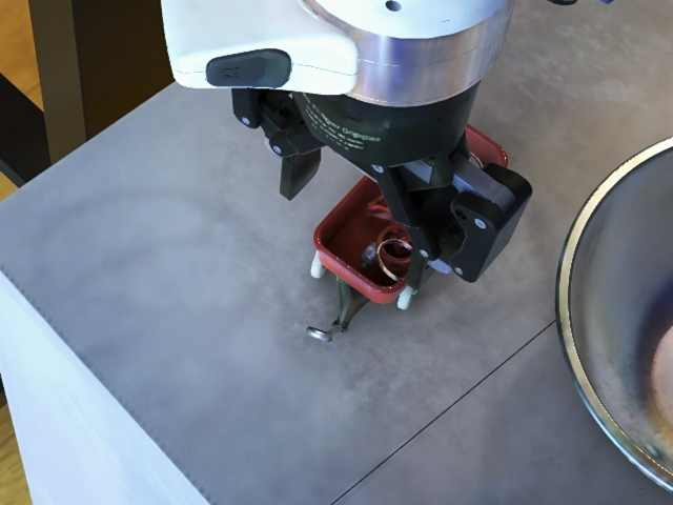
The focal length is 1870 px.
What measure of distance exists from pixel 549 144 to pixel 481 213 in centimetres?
20.3

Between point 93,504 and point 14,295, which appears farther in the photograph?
point 93,504

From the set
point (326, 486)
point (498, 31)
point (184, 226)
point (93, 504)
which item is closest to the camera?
point (498, 31)

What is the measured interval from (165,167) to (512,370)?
199mm

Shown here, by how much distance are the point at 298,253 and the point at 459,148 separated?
0.167 m

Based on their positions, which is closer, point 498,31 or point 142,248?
point 498,31

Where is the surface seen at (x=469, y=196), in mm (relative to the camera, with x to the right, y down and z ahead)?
(54, -23, 763)

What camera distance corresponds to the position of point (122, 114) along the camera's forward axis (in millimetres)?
1394

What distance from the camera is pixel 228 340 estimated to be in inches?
34.95

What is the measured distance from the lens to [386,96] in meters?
0.684

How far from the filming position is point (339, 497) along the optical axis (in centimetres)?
85.4

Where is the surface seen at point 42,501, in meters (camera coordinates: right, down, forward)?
(-0.188, 0.159, 1.200)

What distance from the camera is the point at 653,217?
0.889 meters

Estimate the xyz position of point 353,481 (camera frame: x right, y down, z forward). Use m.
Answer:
(0.008, 0.105, 0.858)

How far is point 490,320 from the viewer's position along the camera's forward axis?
0.900 m

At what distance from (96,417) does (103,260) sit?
0.082 meters

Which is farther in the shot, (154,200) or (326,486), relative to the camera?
(154,200)

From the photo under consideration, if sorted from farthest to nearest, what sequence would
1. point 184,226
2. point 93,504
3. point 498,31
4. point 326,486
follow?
point 93,504, point 184,226, point 326,486, point 498,31

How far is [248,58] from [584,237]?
231 mm

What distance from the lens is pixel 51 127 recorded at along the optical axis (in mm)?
1421

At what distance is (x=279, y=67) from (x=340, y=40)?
29 mm

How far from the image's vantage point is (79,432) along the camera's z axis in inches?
38.71

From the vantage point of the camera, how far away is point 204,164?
36.71 inches
